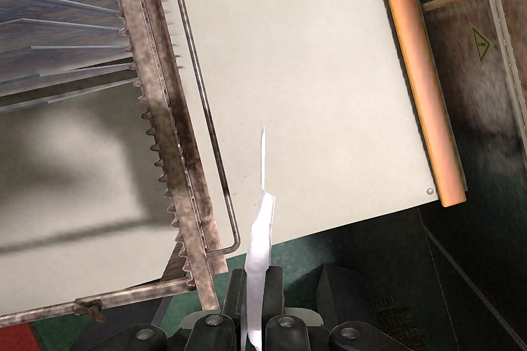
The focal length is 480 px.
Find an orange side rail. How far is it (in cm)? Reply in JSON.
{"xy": [415, 34], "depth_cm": 59.3}
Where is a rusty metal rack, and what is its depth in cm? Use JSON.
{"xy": [173, 109], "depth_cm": 47.7}
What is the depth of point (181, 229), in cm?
42.1
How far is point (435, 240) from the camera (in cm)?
127.5
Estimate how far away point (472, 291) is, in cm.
105.0
